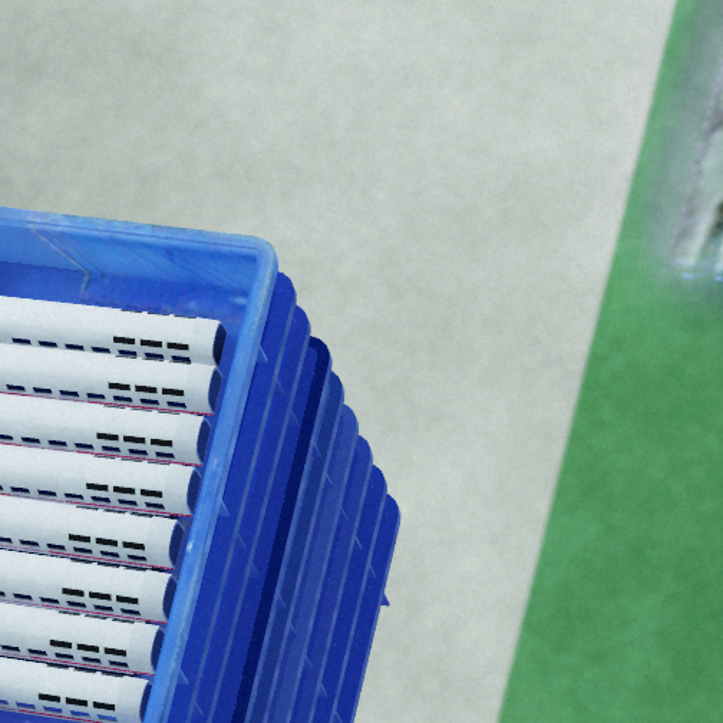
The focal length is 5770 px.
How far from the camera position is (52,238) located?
4534mm

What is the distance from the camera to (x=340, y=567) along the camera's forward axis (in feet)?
15.623

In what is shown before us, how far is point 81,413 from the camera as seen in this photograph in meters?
4.472

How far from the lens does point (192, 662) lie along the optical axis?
14.466 feet

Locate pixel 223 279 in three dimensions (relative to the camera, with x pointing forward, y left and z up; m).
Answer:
(4.523, 0.108, 0.065)

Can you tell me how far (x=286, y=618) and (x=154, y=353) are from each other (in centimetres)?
25.2

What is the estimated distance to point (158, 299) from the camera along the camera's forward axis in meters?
4.544

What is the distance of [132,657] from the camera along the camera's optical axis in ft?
14.383

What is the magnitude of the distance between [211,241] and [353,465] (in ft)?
1.239

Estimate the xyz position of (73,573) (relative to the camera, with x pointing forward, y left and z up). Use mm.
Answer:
(4415, 220, -161)

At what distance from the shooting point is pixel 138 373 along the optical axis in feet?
14.688

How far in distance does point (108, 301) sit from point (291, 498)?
0.216m

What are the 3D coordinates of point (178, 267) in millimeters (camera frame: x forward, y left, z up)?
(4525, 143, 74)

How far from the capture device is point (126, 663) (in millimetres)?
4416

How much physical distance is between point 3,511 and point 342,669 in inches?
17.86

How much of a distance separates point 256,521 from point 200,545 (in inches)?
5.72

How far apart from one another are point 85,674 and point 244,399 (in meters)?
0.246

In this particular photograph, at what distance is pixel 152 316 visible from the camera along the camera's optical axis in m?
4.498
